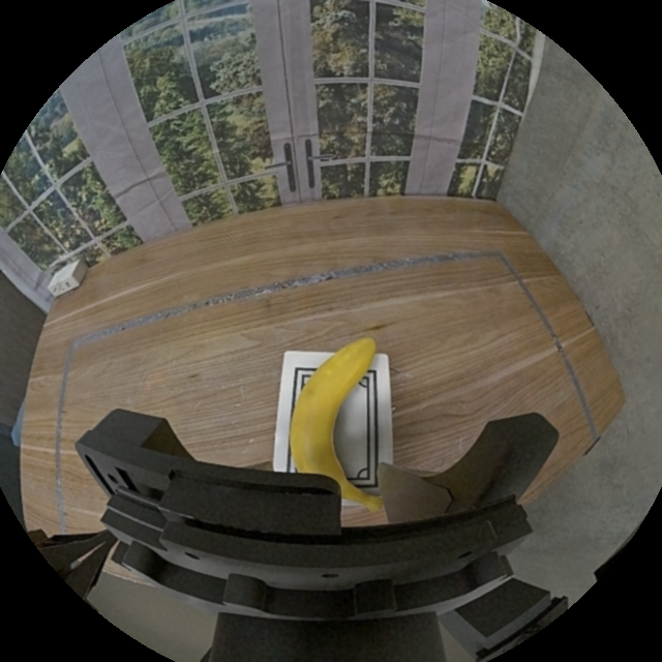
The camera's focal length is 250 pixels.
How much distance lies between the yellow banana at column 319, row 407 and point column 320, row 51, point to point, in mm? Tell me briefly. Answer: Just about 589mm.
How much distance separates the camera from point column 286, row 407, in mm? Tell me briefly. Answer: Looks like 244mm.
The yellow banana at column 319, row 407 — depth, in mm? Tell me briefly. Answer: About 209mm from the camera.
